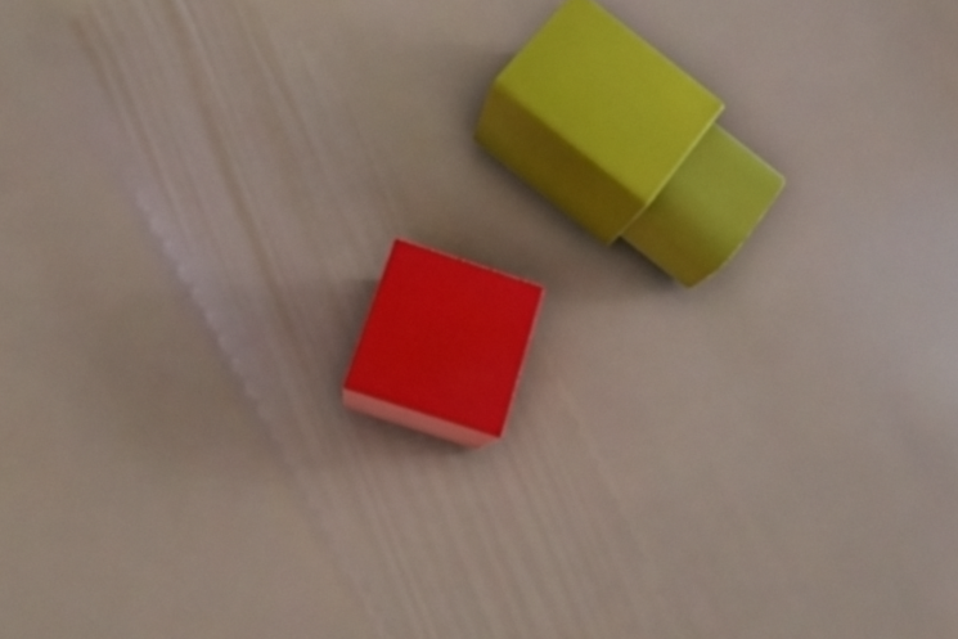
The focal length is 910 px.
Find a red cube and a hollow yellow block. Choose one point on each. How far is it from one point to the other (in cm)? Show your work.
Red cube: pixel (423, 345), depth ≈ 16.8 cm
Hollow yellow block: pixel (566, 102), depth ≈ 18.6 cm
Difference across the image ≈ 5.6 cm
Depth difference = 18.6 - 16.8 = 1.8 cm
Distance = √(difference across the image² + depth difference²) = √(5.6² + 1.8²) = 5.9 cm
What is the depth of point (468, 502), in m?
0.192
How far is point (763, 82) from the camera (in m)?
0.233
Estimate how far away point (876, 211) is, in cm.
22.8
